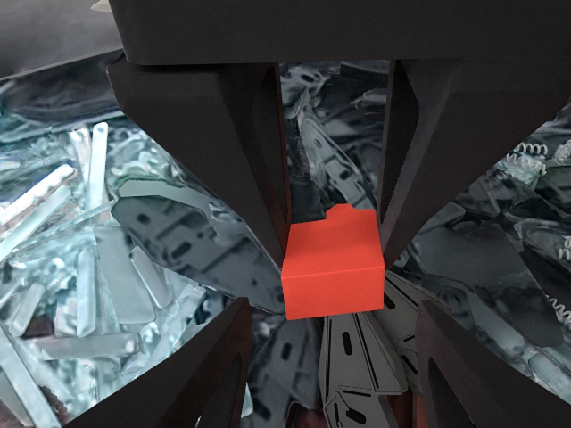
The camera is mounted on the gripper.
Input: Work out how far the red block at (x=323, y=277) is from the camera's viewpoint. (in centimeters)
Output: 11.0 centimeters
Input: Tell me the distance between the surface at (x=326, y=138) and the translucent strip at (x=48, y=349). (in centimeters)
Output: 21.9 centimeters
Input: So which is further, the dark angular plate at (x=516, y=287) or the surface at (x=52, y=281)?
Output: the surface at (x=52, y=281)
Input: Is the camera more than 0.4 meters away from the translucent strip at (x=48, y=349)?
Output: no
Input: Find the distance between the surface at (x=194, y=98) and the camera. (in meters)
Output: 0.064 meters
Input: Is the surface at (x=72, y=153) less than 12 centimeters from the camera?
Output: no
